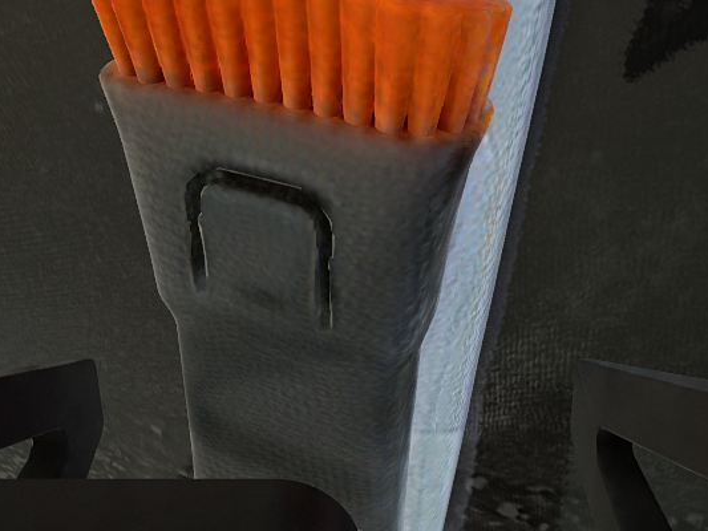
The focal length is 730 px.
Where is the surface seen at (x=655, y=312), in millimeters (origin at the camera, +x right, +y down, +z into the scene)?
(82, 13, 197)

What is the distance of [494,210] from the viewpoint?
0.455 ft

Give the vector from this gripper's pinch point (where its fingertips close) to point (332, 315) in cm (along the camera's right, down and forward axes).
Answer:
(0.0, -1.6, -3.2)

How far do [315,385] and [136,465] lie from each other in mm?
283

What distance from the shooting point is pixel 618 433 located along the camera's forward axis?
10.6 centimetres

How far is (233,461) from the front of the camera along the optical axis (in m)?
0.134

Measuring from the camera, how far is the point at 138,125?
95 millimetres

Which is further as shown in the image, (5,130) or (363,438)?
(5,130)

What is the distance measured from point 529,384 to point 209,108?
0.556 feet

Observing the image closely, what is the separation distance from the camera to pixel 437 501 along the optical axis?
0.188 m

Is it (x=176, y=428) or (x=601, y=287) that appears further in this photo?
(x=176, y=428)

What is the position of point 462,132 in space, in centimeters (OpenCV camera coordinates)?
(1.3, -1.6, 8.6)

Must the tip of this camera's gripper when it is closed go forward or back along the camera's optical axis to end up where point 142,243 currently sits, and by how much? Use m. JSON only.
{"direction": "forward", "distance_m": 0.120}

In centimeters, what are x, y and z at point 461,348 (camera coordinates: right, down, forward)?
(2.3, 1.8, 15.8)

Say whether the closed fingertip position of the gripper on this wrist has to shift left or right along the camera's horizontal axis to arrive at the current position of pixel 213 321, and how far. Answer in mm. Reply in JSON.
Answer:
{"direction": "left", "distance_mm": 18}

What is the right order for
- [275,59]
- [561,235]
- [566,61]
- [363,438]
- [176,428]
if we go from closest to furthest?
[275,59], [363,438], [566,61], [561,235], [176,428]

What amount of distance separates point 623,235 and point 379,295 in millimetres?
112

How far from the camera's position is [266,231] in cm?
9.5

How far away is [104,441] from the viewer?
1.173ft

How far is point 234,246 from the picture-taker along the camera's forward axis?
0.099m

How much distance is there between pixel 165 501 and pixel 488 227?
0.333 feet

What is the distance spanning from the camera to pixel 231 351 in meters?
0.114

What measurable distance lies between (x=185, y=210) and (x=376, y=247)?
0.027 metres

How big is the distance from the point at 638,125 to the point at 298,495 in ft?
0.470

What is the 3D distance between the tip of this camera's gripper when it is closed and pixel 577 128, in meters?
0.088

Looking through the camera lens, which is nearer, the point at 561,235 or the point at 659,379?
the point at 659,379

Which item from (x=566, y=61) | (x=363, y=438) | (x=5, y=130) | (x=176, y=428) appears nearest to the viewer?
(x=363, y=438)
